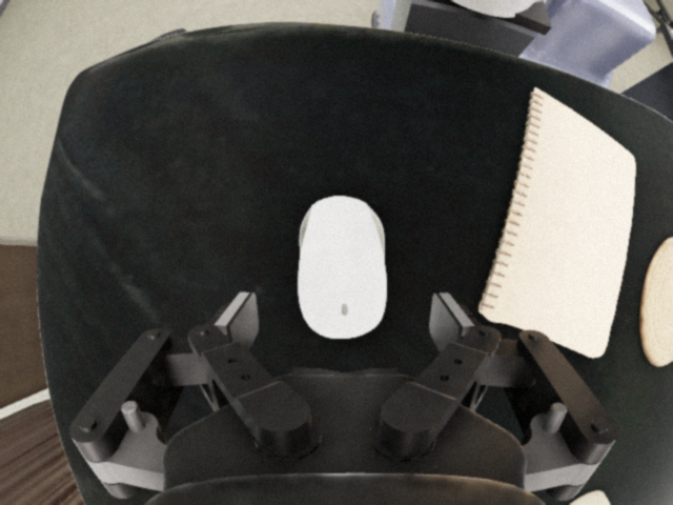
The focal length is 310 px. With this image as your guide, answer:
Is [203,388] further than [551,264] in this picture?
No

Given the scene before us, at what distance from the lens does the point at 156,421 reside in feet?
0.219

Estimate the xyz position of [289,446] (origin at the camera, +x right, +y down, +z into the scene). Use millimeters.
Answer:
(-9, 39, 54)

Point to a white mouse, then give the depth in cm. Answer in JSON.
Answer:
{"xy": [351, 285], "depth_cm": 19.7}

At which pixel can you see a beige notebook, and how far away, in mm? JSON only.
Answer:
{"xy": [583, 216], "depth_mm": 218}

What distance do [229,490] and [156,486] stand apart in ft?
0.174

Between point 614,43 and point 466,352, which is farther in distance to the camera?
point 614,43

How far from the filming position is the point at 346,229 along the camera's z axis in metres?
0.197

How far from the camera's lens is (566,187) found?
0.218m

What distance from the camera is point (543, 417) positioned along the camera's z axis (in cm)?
6.6

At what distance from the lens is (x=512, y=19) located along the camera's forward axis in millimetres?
226

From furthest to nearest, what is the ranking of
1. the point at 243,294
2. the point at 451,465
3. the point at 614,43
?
the point at 614,43, the point at 243,294, the point at 451,465

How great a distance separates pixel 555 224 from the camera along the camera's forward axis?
218 mm

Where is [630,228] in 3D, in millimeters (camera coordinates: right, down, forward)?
(296, -24, 216)

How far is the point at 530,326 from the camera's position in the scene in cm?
21.7

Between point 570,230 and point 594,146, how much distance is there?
0.096 m

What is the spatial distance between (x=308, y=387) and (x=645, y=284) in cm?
36.8

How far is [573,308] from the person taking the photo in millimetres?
215

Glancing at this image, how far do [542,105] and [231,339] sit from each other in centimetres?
30.0
